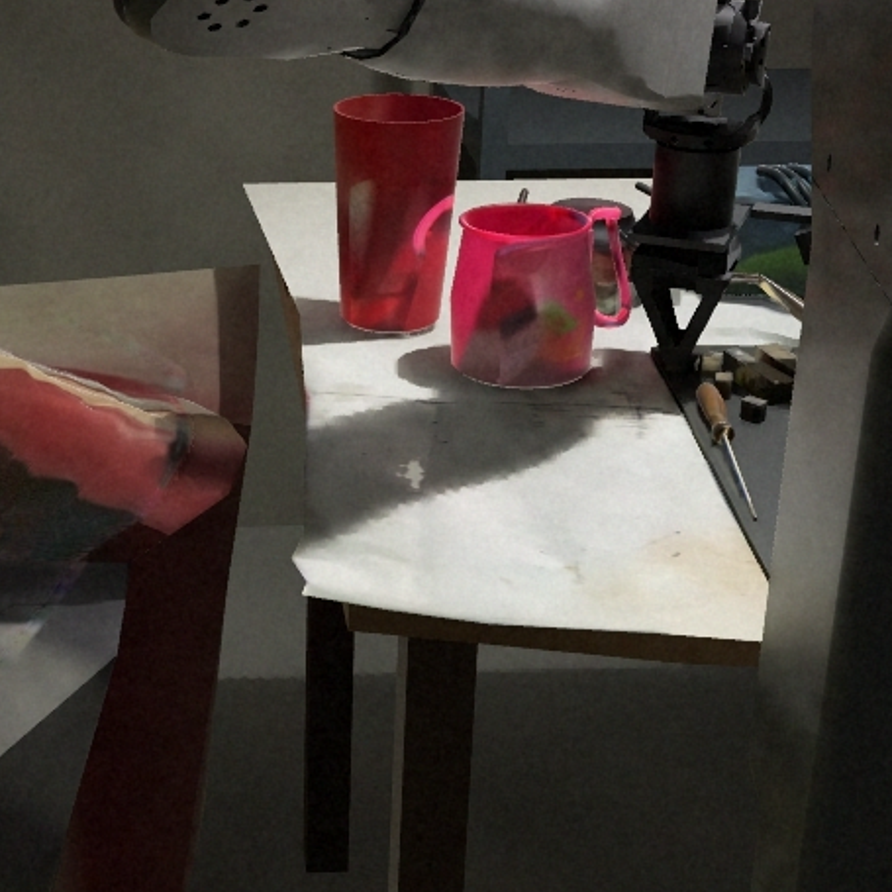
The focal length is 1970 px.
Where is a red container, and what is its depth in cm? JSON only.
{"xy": [389, 173], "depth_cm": 141.8}
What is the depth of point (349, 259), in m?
1.467
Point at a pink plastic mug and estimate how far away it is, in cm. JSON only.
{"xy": [544, 255], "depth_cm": 135.2}
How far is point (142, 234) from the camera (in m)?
2.710
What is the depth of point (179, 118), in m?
2.645
